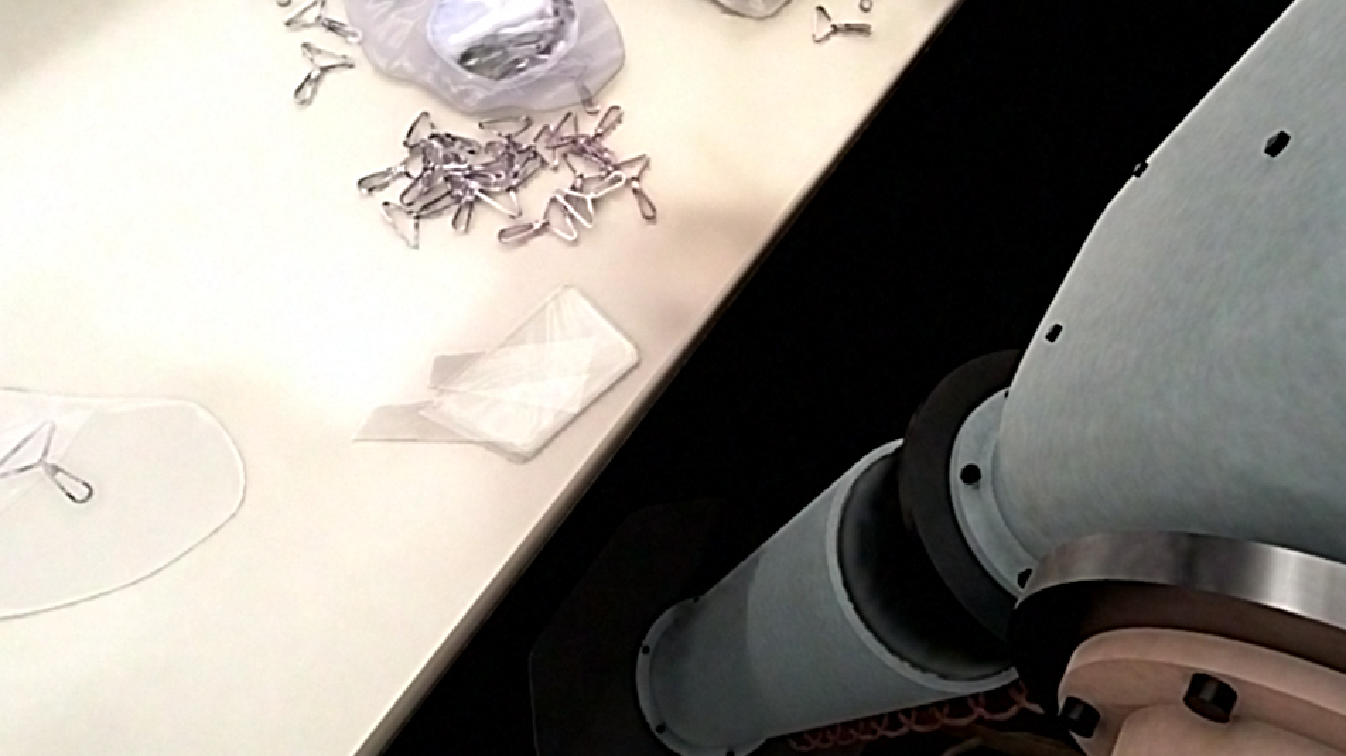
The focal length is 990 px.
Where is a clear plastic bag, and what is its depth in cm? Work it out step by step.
Location: (554, 379)
Edges: (477, 429), (600, 316)
Size in the image = √((600 − 477)² + (429 − 316)²) = 167 px
True size ≈ 13.1 cm
Distance from the camera = focal length × true size / size in the image = 990 × 13.1 / 167 = 77.7 cm
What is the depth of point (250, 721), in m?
0.62
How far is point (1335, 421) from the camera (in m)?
0.22
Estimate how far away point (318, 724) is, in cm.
62.9
